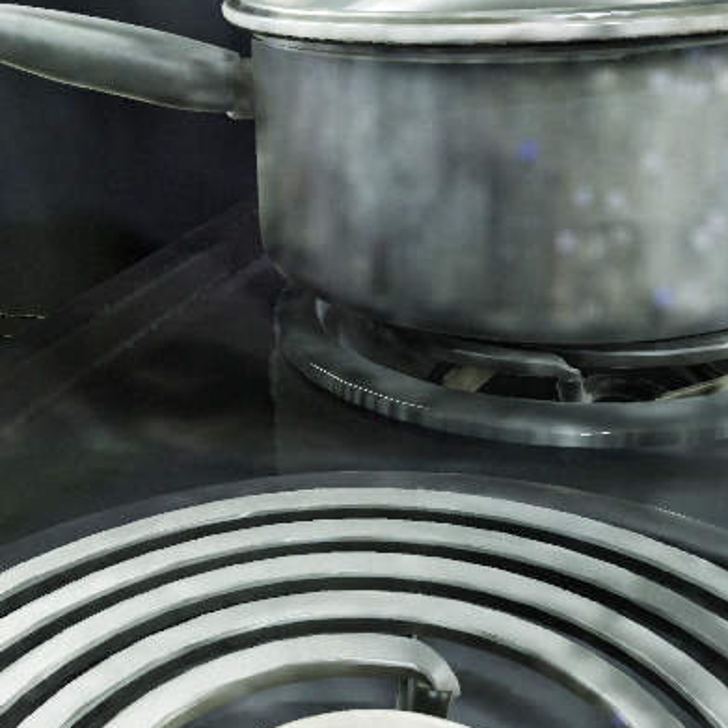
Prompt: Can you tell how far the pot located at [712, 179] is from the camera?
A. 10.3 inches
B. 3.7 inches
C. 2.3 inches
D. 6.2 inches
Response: A. 10.3 inches

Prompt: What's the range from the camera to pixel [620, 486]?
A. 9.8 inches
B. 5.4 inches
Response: A. 9.8 inches

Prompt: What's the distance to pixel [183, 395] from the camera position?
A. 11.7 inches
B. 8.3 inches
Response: A. 11.7 inches

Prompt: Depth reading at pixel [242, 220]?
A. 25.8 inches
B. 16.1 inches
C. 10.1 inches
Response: B. 16.1 inches

